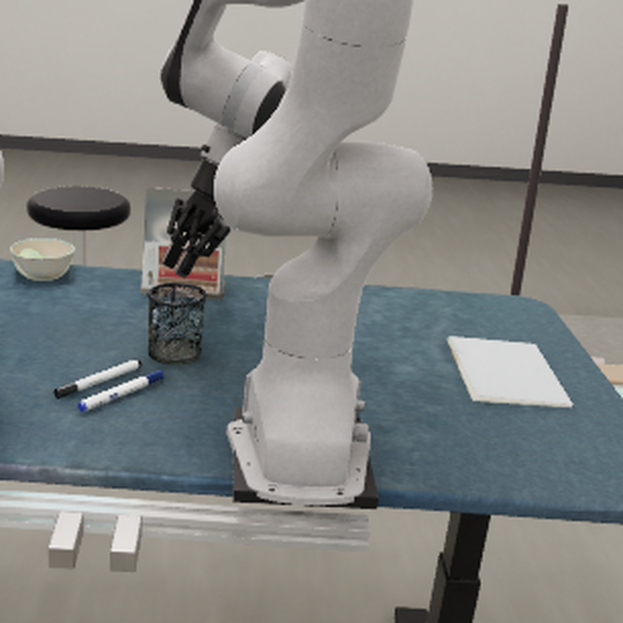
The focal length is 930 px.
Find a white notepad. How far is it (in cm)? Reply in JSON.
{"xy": [520, 367], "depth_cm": 146.4}
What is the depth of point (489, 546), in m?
2.270
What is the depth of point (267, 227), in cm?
103.9
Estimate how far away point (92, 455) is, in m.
1.164
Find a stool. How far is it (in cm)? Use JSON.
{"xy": [66, 212], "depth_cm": 283.0}
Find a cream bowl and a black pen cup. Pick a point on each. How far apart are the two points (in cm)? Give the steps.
Cream bowl: pixel (45, 269), depth ≈ 164.7 cm
Black pen cup: pixel (178, 351), depth ≈ 139.9 cm
Gap across the image ≈ 28.8 cm
Depth gap = 164.7 − 139.9 = 24.8 cm
Straight-line distance = √(gap across the image² + depth gap²) = √(28.8² + 24.8²) = 38.0 cm
